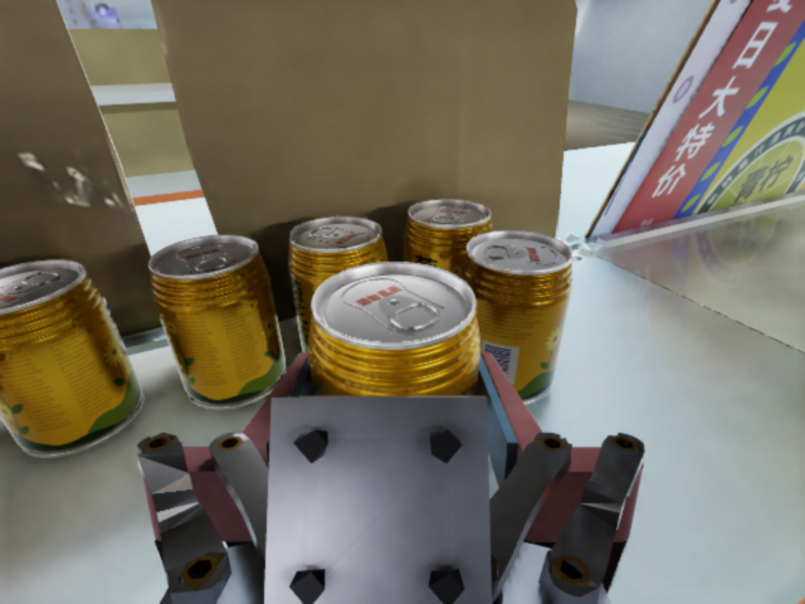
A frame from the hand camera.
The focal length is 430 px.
what's the side-to-side gap from the fingers to the gold can at (87, 398)
1. 16.3 centimetres right
2. 16.3 centimetres left
-> 2
Teleop check: in the wrist view, should I jog up or down to line up with the gold can at (87, 398), and how far?
1. 3.3 centimetres up
2. 3.3 centimetres down
-> 2
